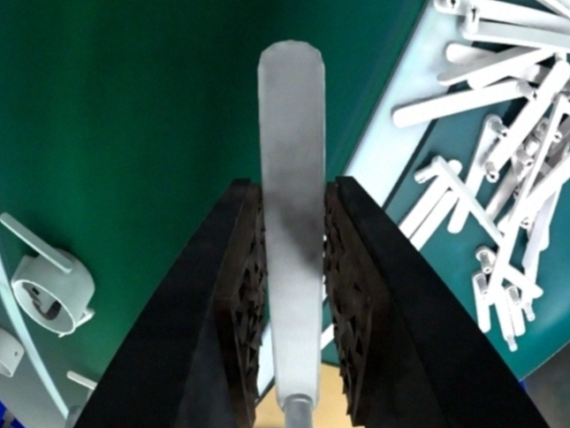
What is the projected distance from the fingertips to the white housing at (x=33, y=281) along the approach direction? 17 cm.
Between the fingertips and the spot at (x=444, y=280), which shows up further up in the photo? The fingertips.
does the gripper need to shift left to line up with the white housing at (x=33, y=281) Yes.
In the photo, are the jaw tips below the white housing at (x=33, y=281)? No.
